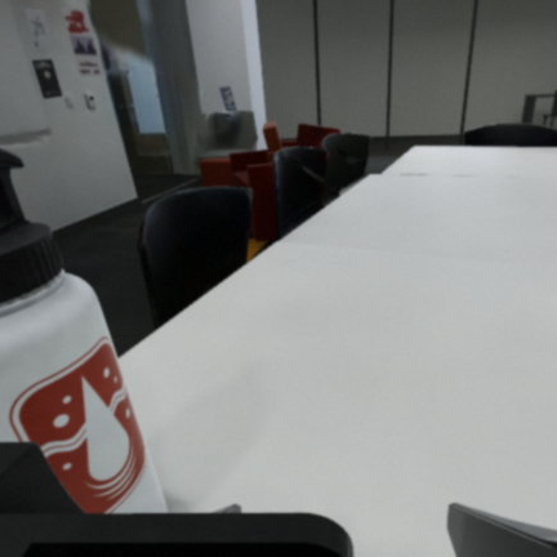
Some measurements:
In which lateral direction, left or right, does the surface at <388, 419> sit relative to the gripper?
Right.
which way to nudge the arm for the surface at <419, 370>, left or right
Right.
what depth is the surface at <388, 419> at
Report lengths in cm.
38.8 cm.
Distance the end effector must still advance to come level with the surface at <419, 370>, in cm?
28.9 cm.
